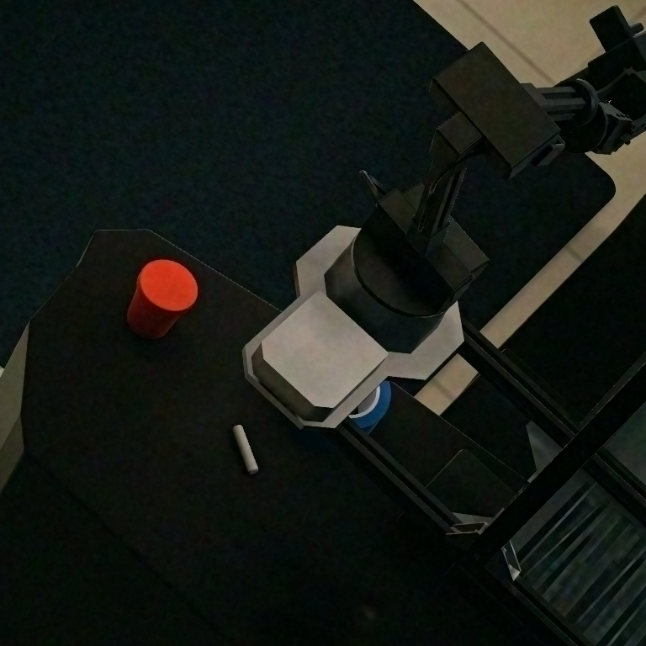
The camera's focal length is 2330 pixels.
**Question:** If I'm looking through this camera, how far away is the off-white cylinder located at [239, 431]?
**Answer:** Depth: 2.19 meters.

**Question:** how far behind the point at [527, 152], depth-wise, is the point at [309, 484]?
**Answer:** Roughly 0.47 meters farther from the camera.

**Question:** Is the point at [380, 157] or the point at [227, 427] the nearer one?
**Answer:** The closer one is the point at [227, 427].

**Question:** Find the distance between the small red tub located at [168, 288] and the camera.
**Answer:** 2.18 meters or so.

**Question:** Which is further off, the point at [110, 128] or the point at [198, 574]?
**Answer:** It's the point at [110, 128].

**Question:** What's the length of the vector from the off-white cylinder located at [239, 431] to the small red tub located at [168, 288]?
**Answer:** About 0.15 meters, straight-line.

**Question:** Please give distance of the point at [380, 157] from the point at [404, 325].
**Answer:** About 1.25 meters.

